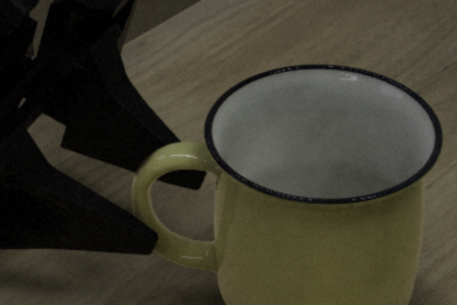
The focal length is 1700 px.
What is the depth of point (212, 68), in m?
0.88
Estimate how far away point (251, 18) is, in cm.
91.5
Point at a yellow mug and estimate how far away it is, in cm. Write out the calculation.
Position in the image: (308, 187)
Edge pixels: (137, 168), (422, 226)
Apparent size = √((422 - 137)² + (226 - 168)²) = 291 px
Real size ≈ 11.9 cm
Distance = focal length · real size / apparent size = 1700 · 11.9 / 291 = 69.5 cm
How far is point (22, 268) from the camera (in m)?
0.76
